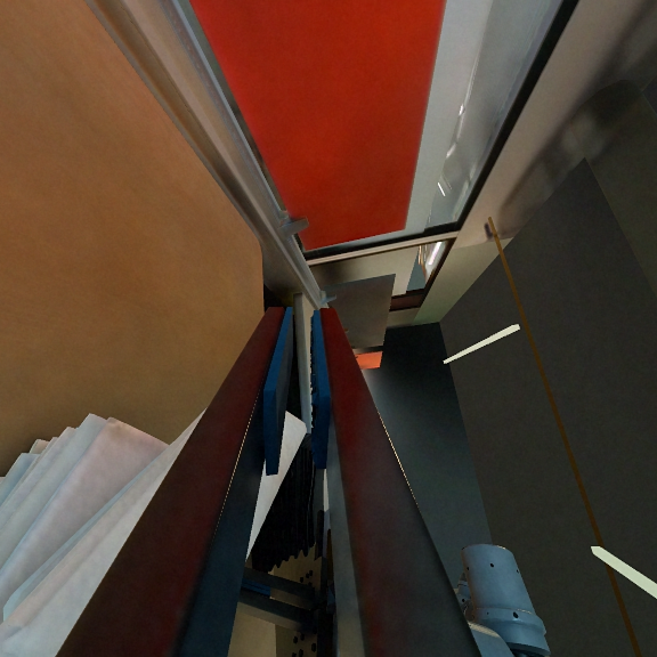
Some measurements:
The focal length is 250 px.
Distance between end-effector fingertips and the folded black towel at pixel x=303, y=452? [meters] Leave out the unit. 0.375
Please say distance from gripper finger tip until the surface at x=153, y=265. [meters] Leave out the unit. 0.269
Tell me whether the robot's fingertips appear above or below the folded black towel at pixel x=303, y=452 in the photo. above
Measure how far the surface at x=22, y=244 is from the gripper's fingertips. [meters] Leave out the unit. 0.218
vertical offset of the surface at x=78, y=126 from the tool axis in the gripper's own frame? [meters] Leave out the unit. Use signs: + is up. 0.122
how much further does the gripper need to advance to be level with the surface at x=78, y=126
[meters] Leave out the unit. 0.190
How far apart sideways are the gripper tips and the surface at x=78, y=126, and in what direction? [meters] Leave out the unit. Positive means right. -0.199
